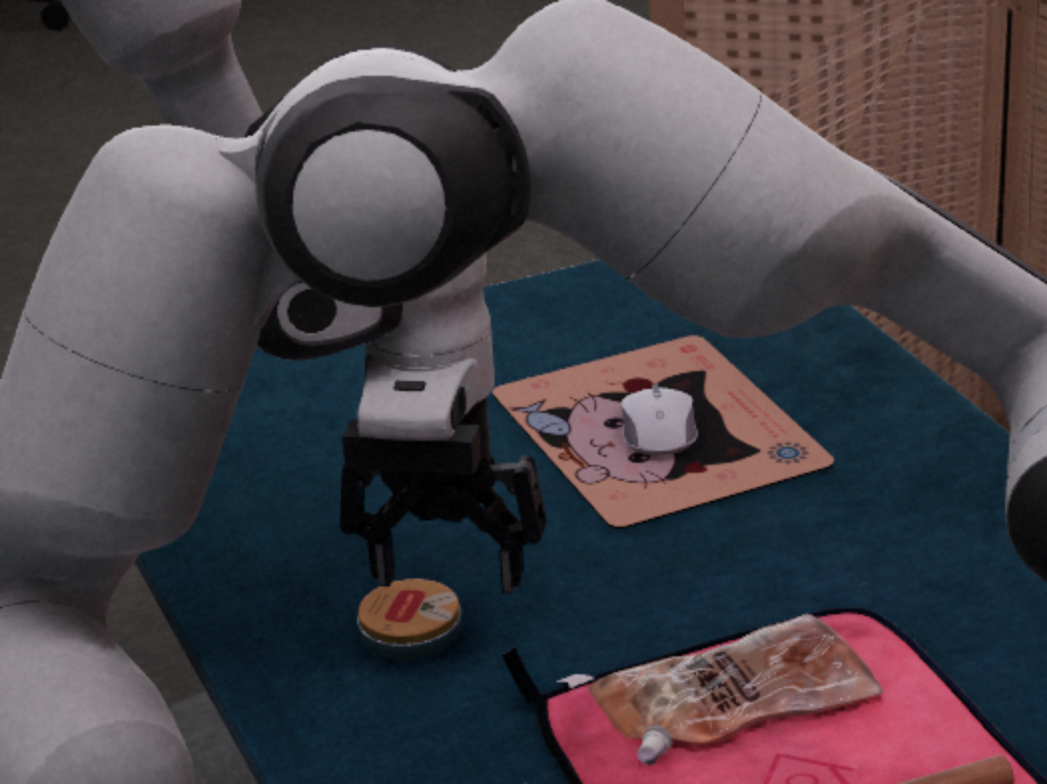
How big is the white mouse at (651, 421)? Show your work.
Physical span ≈ 6.0 cm
Edges: (622, 426), (693, 414)
Span in the image = √((693 - 622)² + (426 - 414)²) = 72 px
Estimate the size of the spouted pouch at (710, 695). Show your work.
Physical span ≈ 18.1 cm
Edges: (614, 725), (855, 650)
Span in the image = √((855 - 614)² + (725 - 650)²) = 252 px
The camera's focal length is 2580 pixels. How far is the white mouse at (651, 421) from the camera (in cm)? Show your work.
Distance = focal length × physical span / span in the image = 2580 × 6.0 / 72 = 215.0 cm
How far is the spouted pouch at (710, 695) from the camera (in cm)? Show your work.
Distance = focal length × physical span / span in the image = 2580 × 18.1 / 252 = 185.3 cm
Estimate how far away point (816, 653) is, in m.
1.84
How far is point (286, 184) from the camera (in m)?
1.13
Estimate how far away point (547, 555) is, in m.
2.01
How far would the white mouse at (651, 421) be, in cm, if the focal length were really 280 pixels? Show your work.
Distance = focal length × physical span / span in the image = 280 × 6.0 / 72 = 23.3 cm
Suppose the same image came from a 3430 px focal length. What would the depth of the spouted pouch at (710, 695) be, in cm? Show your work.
Distance = focal length × physical span / span in the image = 3430 × 18.1 / 252 = 246.4 cm
